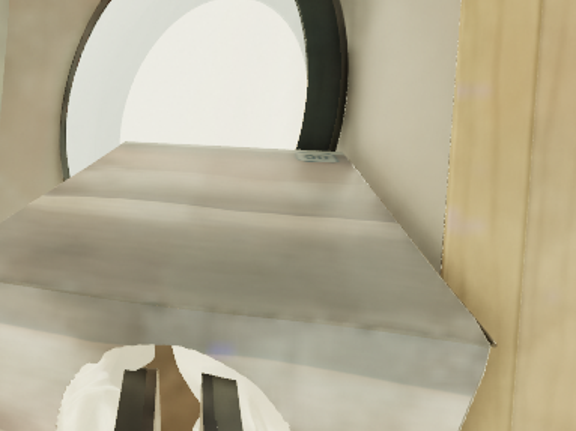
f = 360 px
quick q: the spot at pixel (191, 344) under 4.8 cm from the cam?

no

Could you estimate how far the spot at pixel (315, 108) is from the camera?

20.8 cm

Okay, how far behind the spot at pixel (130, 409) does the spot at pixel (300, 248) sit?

2.9 cm

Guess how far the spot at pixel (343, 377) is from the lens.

7.6 cm

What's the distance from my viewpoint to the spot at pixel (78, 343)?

6.9 cm

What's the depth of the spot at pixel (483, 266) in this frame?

10.1 cm

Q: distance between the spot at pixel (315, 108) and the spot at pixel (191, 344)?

16.4 cm

